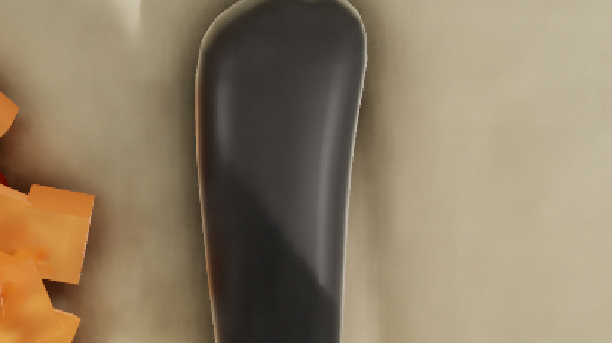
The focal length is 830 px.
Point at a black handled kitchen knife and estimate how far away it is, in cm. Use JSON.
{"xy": [287, 144], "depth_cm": 8.7}
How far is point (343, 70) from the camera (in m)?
0.085
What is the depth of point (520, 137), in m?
0.106
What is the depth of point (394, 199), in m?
0.107
